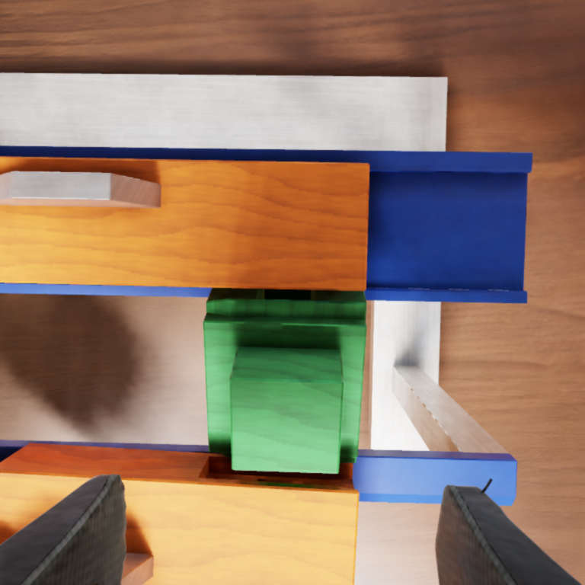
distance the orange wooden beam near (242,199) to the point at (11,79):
21 cm
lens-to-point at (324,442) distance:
13 cm
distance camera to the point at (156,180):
13 cm
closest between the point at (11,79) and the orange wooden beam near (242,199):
The orange wooden beam near (242,199)
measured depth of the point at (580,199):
29 cm
